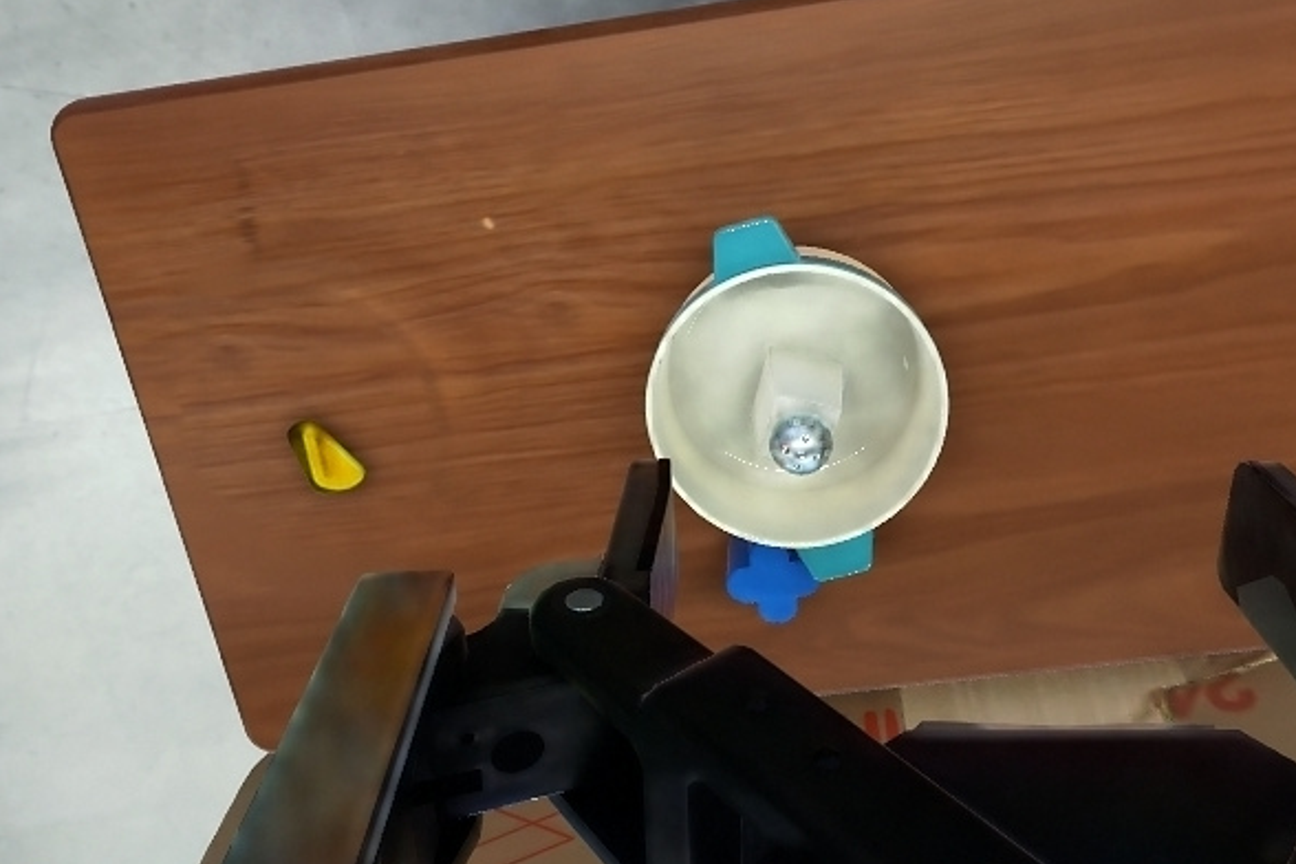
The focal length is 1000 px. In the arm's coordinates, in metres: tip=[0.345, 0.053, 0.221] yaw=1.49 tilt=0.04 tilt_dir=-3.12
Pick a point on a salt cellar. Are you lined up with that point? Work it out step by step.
Salt cellar: at (787, 424)
Spot straight below the gripper: (830, 215)
Gap right in the picture ≈ -0.020 m
Gap up in the picture ≈ -0.071 m
Picture right, in the arm's axes = (cos(yaw), sin(yaw)) = (cos(1.49), sin(1.49)) = (0.081, 0.997)
Picture up, in the arm's axes = (-sin(yaw), cos(yaw)) = (-0.997, 0.081)
Move = gap right × picture right + gap up × picture up = -0.020 × (0.081, 0.997) + (-0.071) × (-0.997, 0.081) = (0.069, -0.026) m
Target = tip + move = (0.345, 0.053) + (0.069, -0.026) = (0.414, 0.027) m
Distance to move = √(0.069² + (-0.026)²) = 0.074 m
Lined up (within 0.02 m)? 0.074 ≥ 0.02, so no
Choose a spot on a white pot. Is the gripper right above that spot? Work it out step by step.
White pot: at (759, 501)
Spot straight below the gripper: (830, 215)
Gap right in the picture ≈ -0.032 m
Gap up in the picture ≈ -0.127 m
Picture right, in the arm's axes = (cos(yaw), sin(yaw)) = (cos(1.49), sin(1.49)) = (0.081, 0.997)
Picture up, in the arm's axes = (-sin(yaw), cos(yaw)) = (-0.997, 0.081)
Move = gap right × picture right + gap up × picture up = -0.032 × (0.081, 0.997) + (-0.127) × (-0.997, 0.081) = (0.124, -0.042) m
Target = tip + move = (0.345, 0.053) + (0.124, -0.042) = (0.469, 0.011) m
Distance to move = √(0.124² + (-0.042)²) = 0.131 m
Lined up (within 0.02 m)? 0.131 ≥ 0.02, so no
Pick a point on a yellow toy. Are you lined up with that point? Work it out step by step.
Yellow toy: at (314, 448)
Spot straight below the gripper: (830, 215)
Gap right in the picture ≈ -0.245 m
Gap up in the picture ≈ -0.109 m
Picture right, in the arm's axes = (cos(yaw), sin(yaw)) = (cos(1.49), sin(1.49)) = (0.081, 0.997)
Picture up, in the arm's axes = (-sin(yaw), cos(yaw)) = (-0.997, 0.081)
Move = gap right × picture right + gap up × picture up = -0.245 × (0.081, 0.997) + (-0.109) × (-0.997, 0.081) = (0.089, -0.253) m
Target = tip + move = (0.345, 0.053) + (0.089, -0.253) = (0.434, -0.200) m
Distance to move = √(0.089² + (-0.253)²) = 0.268 m
Lined up (within 0.02 m)? 0.268 ≥ 0.02, so no
